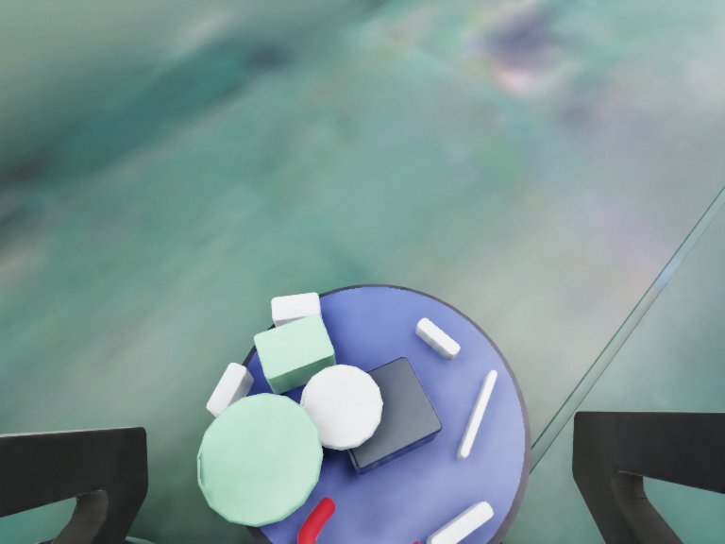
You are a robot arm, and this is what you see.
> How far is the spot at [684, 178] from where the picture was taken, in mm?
182
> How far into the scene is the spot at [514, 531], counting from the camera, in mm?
119
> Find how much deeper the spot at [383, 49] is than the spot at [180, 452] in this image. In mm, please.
95
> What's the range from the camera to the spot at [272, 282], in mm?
156
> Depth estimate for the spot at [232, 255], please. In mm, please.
161
